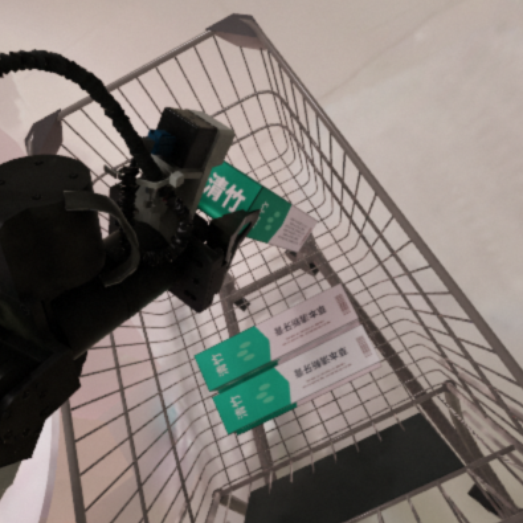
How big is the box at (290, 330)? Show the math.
Physical span ≈ 21.8 cm
Edges: (202, 375), (349, 301)
Apparent span = √((349 − 202)² + (375 − 301)²) = 165 px
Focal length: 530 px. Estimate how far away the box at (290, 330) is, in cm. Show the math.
Distance from the camera = focal length × physical span ÷ apparent span = 530 × 21.8 ÷ 165 = 70.0 cm
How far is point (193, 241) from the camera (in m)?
0.377
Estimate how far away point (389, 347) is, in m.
1.055
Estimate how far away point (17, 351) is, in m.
0.300
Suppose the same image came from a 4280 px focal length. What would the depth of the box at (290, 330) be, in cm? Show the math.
Distance from the camera = focal length × physical span ÷ apparent span = 4280 × 21.8 ÷ 165 = 565.5 cm
